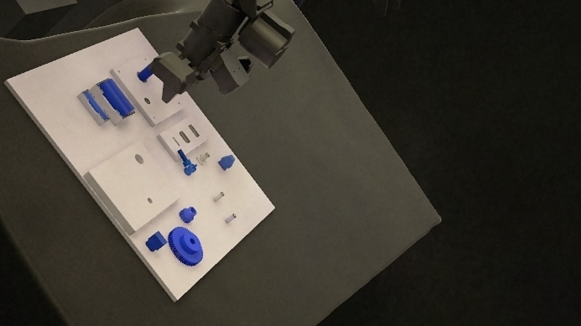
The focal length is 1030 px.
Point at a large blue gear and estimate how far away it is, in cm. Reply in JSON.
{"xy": [189, 252], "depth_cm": 150.5}
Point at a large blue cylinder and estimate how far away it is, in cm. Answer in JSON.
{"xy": [112, 93], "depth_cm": 154.2}
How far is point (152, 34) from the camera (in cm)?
179.2
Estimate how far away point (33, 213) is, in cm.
133.4
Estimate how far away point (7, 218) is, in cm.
129.3
